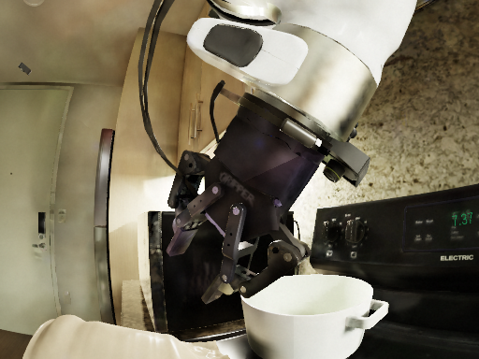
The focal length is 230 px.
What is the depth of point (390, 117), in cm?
49.9
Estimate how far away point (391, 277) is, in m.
0.366
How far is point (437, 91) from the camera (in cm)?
37.2
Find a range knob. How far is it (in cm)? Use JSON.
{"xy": [328, 227], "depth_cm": 52.2}
